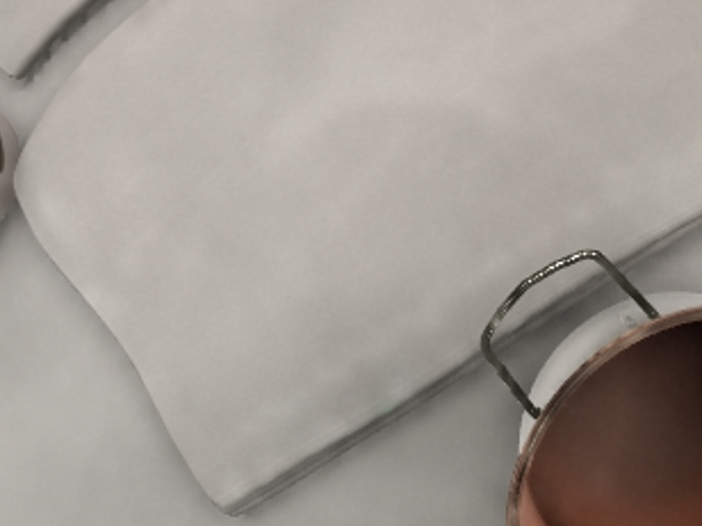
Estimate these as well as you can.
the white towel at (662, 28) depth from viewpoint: 19 cm
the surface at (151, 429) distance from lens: 23 cm
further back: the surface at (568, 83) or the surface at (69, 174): The surface at (69, 174)
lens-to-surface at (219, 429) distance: 22 cm
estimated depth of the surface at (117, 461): 24 cm
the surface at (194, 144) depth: 22 cm
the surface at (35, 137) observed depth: 23 cm
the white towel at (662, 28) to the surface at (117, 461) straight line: 21 cm
